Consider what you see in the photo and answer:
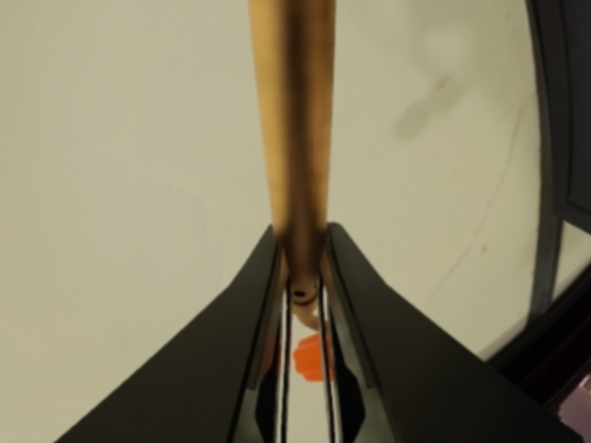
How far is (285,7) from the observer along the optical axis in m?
0.039

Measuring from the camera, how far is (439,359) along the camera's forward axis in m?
0.045

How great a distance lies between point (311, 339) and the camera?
0.548 ft

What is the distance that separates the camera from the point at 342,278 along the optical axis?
70 millimetres

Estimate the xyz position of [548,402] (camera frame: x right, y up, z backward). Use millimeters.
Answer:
(396, -309, -450)

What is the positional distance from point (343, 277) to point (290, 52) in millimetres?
43

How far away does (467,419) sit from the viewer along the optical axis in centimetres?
3.5

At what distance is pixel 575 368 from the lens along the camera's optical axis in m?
0.459

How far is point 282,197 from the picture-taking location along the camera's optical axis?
0.069 m

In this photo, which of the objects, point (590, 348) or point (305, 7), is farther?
point (590, 348)

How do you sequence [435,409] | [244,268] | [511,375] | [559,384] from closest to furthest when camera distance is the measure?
[435,409], [244,268], [559,384], [511,375]

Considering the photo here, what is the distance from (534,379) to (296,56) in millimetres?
680

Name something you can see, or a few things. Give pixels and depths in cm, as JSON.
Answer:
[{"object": "brass torch nozzle", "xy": [294, 66], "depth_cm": 4.6}]

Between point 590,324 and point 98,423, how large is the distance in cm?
76.5

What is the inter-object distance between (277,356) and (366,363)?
0.044 meters

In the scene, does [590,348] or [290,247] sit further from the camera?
[590,348]

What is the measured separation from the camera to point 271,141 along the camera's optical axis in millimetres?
59

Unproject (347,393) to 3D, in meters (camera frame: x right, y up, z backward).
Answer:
(0.012, -0.041, -0.081)
